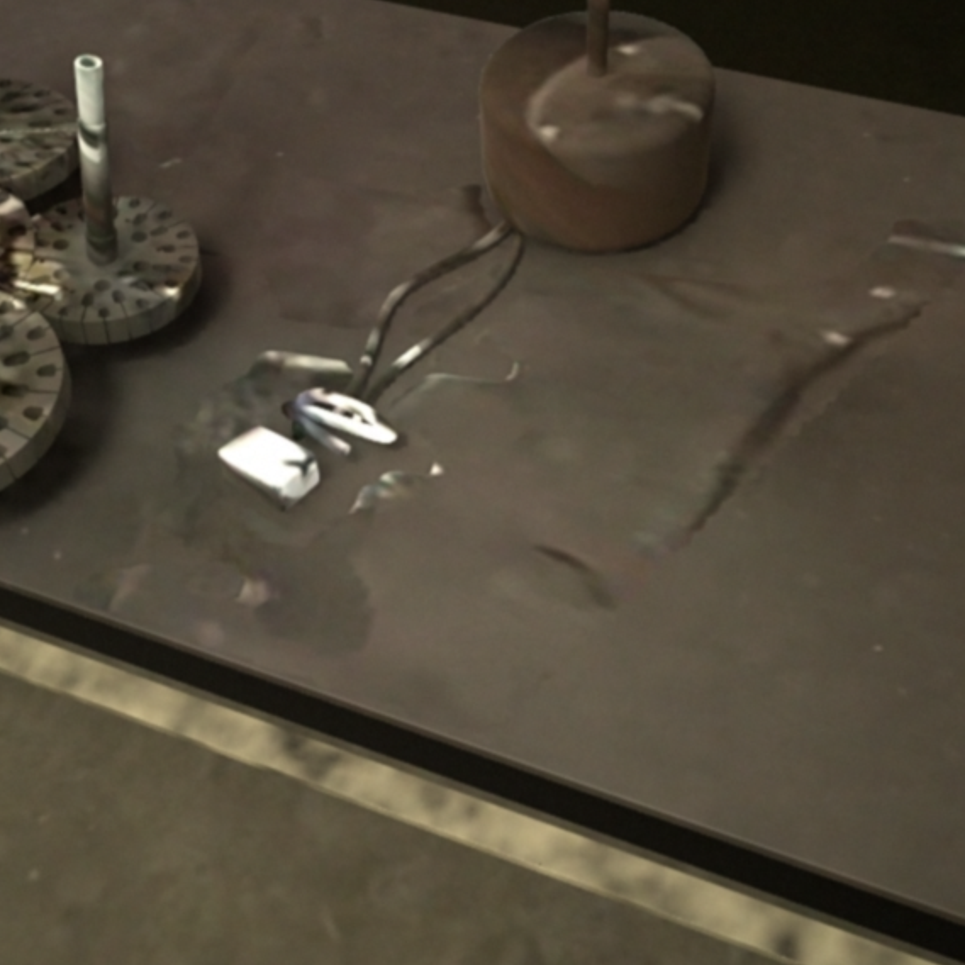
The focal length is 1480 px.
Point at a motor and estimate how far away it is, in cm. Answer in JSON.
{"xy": [638, 131], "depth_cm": 69.3}
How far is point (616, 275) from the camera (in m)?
0.734
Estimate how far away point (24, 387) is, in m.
0.645
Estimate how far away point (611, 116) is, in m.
0.701
